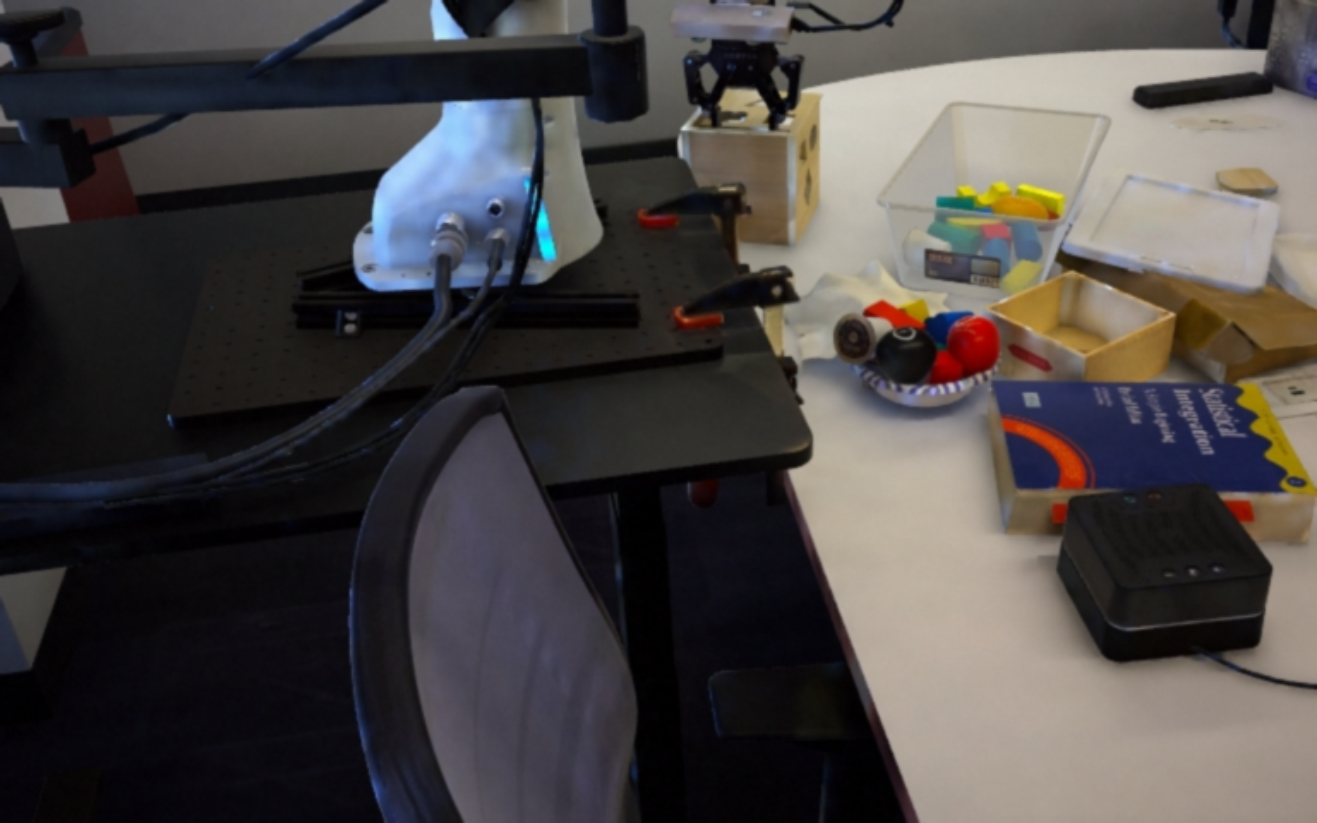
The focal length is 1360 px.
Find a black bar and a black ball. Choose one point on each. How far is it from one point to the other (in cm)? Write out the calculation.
Black bar: pixel (1225, 84), depth ≈ 199.1 cm
Black ball: pixel (899, 359), depth ≈ 128.1 cm
Offset across the image ≈ 74.1 cm
Depth offset = 199.1 − 128.1 = 71.0 cm
Total distance = √(offset across the image² + depth offset²) = √(74.1² + 71.0²) = 102.6 cm
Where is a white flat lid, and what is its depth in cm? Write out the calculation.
Position in the image: (1122, 223)
Edge pixels: (1083, 210), (1272, 251)
Size in pixels = √((1272 − 1083)² + (251 − 210)²) = 193 px
Actual size ≈ 20.3 cm
Distance from the camera = focal length × actual size / size in pixels = 1360 × 20.3 / 193 = 143.0 cm
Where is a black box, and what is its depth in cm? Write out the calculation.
Position in the image: (1142, 540)
Edge pixels: (1062, 582), (1268, 560)
Size in pixels = √((1268 − 1062)² + (582 − 560)²) = 207 px
Actual size ≈ 15.4 cm
Distance from the camera = focal length × actual size / size in pixels = 1360 × 15.4 / 207 = 101.2 cm
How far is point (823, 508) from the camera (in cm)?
120.3
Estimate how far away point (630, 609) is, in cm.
143.3
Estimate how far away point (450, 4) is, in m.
1.044
